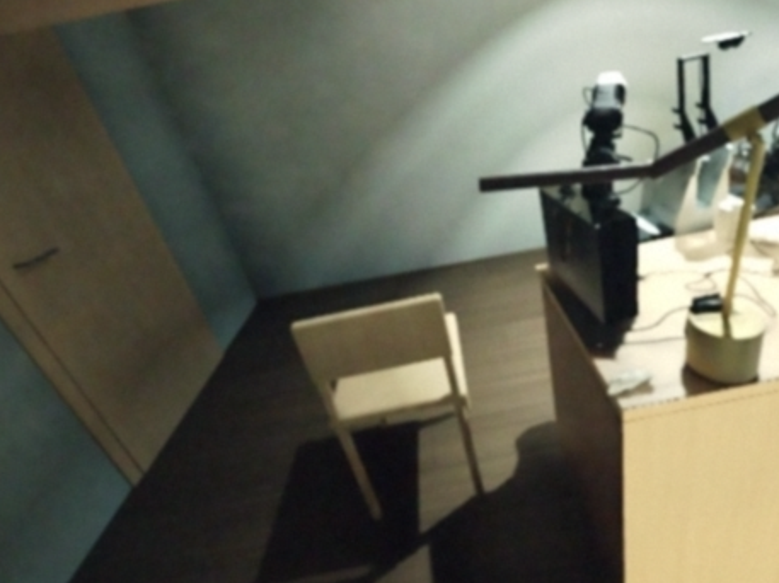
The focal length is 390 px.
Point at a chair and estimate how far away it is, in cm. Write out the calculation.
Pixel: (365, 357)
Opposite edges: (329, 423), (466, 394)
Size in the image = √((466 - 329)² + (423 - 394)²) = 140 px
Real size ≈ 41.3 cm
Depth = focal length · real size / size in the image = 390 · 41.3 / 140 = 115.0 cm
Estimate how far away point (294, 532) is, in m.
1.356
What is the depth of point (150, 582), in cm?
129.6
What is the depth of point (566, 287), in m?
1.071
